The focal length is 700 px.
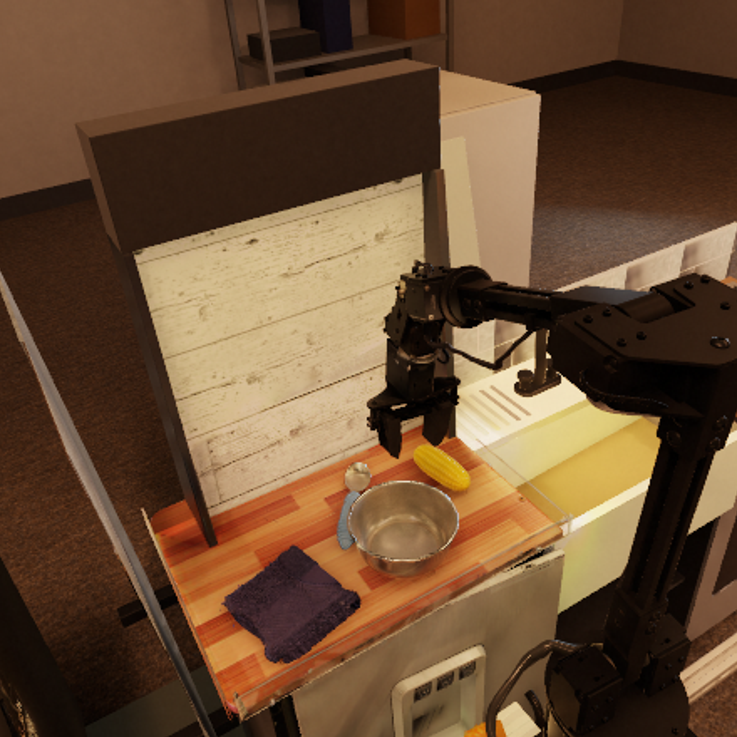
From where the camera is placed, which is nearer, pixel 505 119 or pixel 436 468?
pixel 436 468

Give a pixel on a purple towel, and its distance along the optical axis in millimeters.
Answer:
(288,585), 720 millimeters

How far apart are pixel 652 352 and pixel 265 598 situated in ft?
1.668

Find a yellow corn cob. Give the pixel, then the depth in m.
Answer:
[443,473], 0.819 m

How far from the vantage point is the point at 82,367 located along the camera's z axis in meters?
2.114

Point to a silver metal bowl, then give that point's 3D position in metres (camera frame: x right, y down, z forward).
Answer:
[386,520], at (0.020, 0.172, 0.794)

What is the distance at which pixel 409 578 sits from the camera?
72.0 cm

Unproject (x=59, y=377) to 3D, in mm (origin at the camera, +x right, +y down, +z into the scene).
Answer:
(-927, 27, 2076)

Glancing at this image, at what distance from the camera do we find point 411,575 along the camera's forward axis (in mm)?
713

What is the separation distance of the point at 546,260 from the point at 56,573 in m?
1.853

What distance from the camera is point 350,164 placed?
0.683 m

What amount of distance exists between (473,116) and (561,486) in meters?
0.919

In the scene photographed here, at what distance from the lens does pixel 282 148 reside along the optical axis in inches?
25.16

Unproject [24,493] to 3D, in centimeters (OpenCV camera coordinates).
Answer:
(-82.5, 29.9, 165.9)

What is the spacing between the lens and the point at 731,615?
1.262 m

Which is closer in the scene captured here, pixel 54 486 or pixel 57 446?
pixel 54 486

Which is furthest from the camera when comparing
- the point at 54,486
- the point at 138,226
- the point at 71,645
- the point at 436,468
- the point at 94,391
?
the point at 94,391

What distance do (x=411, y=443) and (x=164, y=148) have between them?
486 mm

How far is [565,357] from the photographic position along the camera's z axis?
0.359m

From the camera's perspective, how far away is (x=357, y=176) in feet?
2.274
